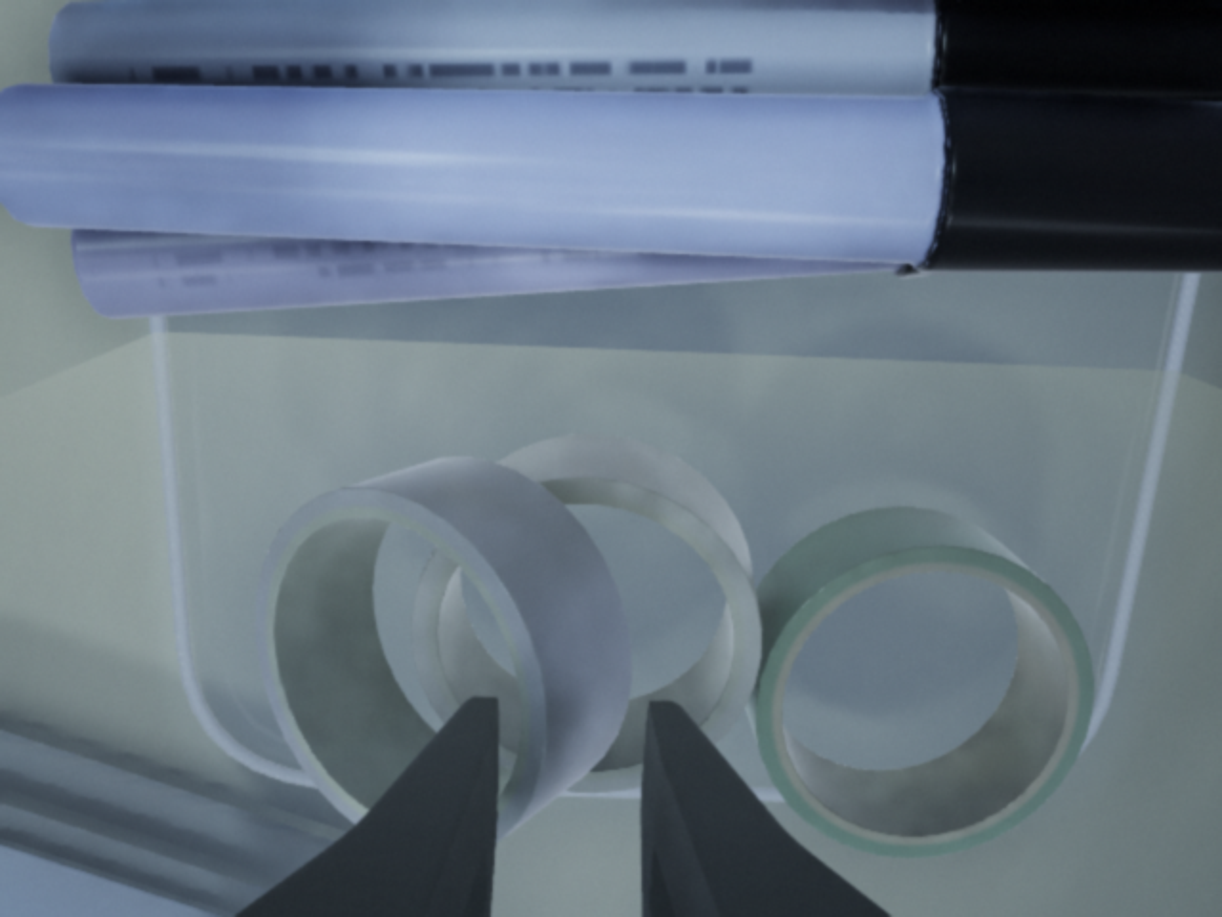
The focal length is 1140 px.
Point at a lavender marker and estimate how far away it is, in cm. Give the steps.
Pixel: (144, 151)
Edges: (471, 244), (473, 89)
Size in pixels = sqrt((473 - 471)^2 + (244 - 89)^2) = 155 px
Actual size ≈ 1.5 cm
Depth = focal length * actual size / size in pixels = 1140 * 1.5 / 155 = 11.0 cm
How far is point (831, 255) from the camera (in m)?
0.116
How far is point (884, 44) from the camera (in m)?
0.115
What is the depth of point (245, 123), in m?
0.111
